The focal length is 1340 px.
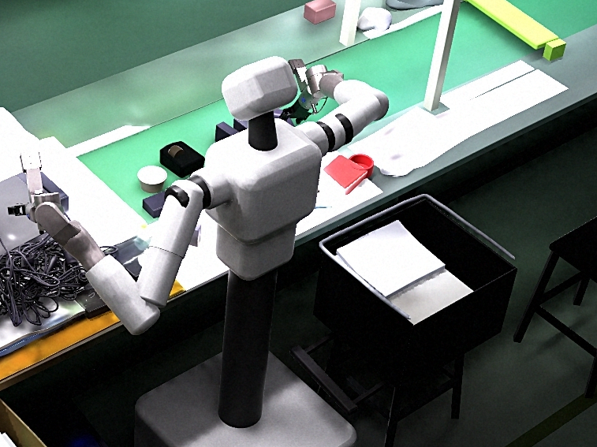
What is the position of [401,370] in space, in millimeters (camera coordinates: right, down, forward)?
(295, 418, 3815)

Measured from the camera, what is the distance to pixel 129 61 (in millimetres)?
5730

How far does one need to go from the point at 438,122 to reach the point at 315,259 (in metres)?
0.639

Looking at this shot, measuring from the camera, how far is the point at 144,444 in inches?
154.89

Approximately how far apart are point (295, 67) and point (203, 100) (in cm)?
37.2

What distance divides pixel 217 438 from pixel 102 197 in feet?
2.510

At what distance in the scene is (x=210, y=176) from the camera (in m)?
3.210

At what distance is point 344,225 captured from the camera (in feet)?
16.482

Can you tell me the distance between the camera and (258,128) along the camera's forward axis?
10.648 feet

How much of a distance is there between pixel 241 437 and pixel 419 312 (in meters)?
0.625

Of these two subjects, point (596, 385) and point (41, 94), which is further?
point (41, 94)

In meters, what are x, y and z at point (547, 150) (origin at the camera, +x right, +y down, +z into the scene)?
(0.972, -0.286, 5.219)

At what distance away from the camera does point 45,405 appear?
3960 millimetres

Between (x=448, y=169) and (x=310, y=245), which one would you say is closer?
(x=448, y=169)

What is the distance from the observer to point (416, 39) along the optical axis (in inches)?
185.92

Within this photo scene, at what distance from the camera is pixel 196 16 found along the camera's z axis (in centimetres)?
605.2

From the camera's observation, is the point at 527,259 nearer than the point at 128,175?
No
